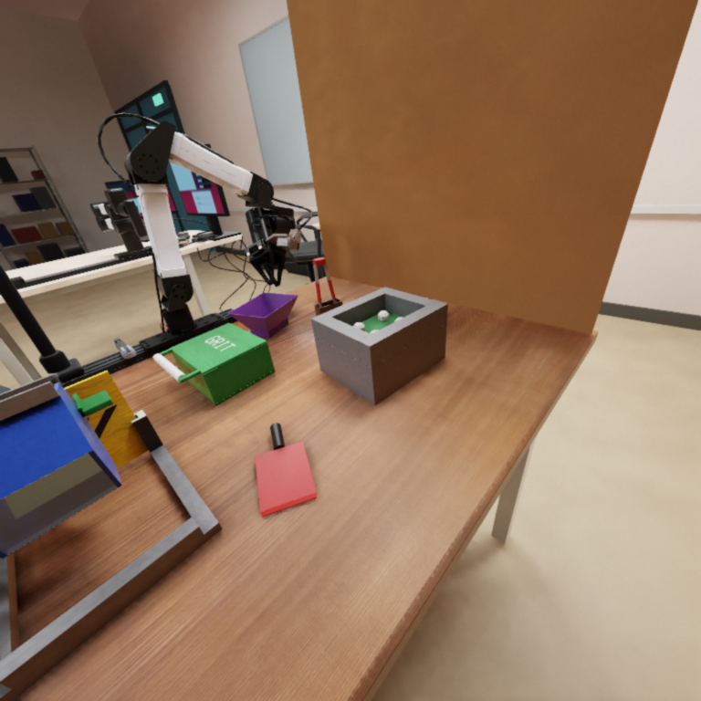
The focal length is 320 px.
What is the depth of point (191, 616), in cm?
30.1
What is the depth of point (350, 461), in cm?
43.7
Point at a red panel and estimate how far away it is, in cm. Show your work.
Position in the image: (289, 473)
Edge pixels: (256, 473), (307, 460)
Apparent size = √((307 - 256)² + (473 - 460)²) = 53 px
True size ≈ 6.9 cm
Distance = focal length × true size / apparent size = 320 × 6.9 / 53 = 41.7 cm
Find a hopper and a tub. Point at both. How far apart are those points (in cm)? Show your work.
Hopper: at (262, 310), depth ≈ 83.8 cm
Tub: at (383, 357), depth ≈ 49.7 cm
Gap in the image plane ≈ 30.7 cm
Depth gap = 83.8 - 49.7 = 34.1 cm
Straight-line distance = √(gap in the image plane² + depth gap²) = √(30.7² + 34.1²) = 45.9 cm
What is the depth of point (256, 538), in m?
0.359
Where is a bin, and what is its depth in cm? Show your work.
Position in the image: (206, 364)
Edge pixels: (180, 382), (267, 343)
Apparent size = √((267 - 180)² + (382 - 343)²) = 95 px
True size ≈ 16.2 cm
Distance = focal length × true size / apparent size = 320 × 16.2 / 95 = 54.6 cm
